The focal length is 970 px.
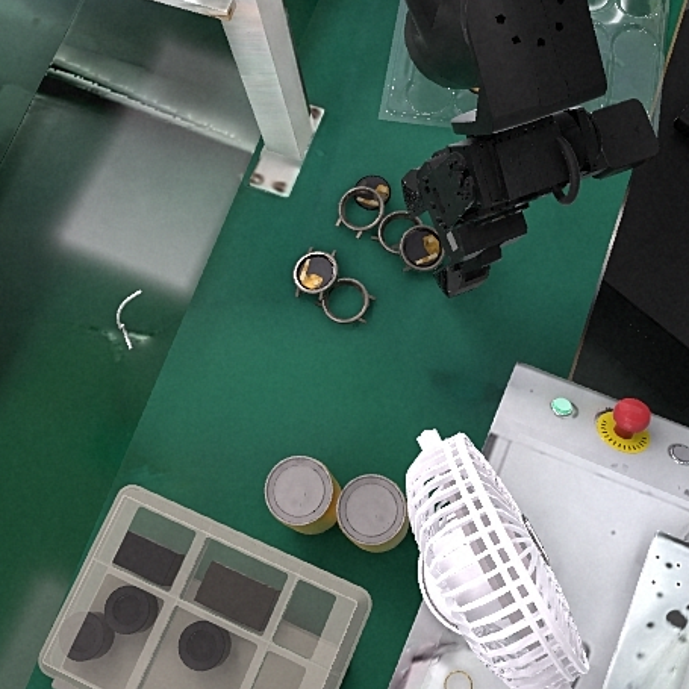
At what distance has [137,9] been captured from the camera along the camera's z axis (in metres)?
1.012

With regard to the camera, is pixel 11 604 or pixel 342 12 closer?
pixel 11 604

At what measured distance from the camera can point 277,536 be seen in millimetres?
859

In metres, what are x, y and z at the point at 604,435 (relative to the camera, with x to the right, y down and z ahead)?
(0.196, 0.068, 0.730)

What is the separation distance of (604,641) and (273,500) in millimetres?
269

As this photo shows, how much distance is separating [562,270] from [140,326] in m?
0.402

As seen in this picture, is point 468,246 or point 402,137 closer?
point 468,246

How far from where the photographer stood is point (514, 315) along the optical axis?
2.927 feet

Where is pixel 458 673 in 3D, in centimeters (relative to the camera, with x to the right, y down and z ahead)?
(7.9, 22.8, 68.5)

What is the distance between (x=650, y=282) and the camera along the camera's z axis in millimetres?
1363

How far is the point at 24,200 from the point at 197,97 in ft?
0.665

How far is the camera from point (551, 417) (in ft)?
2.413

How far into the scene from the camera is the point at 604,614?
27.03 inches

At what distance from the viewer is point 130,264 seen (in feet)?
3.077

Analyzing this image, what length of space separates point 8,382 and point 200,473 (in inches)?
8.20

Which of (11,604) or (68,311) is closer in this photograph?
(11,604)

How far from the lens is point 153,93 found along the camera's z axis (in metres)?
0.985

